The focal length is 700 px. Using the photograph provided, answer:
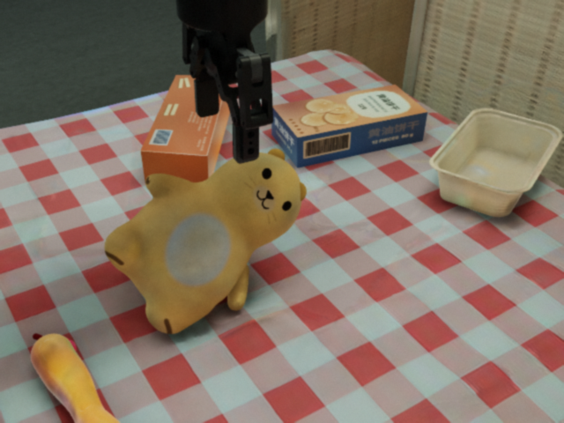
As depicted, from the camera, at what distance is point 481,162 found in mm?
936

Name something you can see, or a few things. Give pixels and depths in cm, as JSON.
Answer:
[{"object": "orange rubber chicken", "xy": [47, 353], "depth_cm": 61.4}, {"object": "yellow plush toy", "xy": [172, 234], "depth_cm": 63.9}, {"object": "beige empty food container", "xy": [493, 181], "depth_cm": 89.9}]

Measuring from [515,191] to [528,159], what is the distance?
16.7 centimetres

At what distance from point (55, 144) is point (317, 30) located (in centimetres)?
66.6

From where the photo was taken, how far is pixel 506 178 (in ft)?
2.973

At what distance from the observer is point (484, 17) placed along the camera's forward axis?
108.8 cm

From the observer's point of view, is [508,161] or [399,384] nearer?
[399,384]

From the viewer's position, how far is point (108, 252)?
0.638 m

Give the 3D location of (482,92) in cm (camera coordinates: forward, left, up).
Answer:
(114.4, -32.5, 19.4)

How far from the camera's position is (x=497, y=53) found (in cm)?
109.6

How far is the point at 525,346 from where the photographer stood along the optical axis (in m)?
0.675

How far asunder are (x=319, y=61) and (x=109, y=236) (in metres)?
0.646

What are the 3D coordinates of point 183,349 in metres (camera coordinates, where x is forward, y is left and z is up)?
(0.666, 0.093, -0.130)

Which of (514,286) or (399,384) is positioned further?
(514,286)

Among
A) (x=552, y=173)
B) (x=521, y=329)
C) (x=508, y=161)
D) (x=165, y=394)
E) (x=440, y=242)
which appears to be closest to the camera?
(x=165, y=394)

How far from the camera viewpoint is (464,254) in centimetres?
78.6

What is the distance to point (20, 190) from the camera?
87.3cm

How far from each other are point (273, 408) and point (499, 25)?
73.1 centimetres
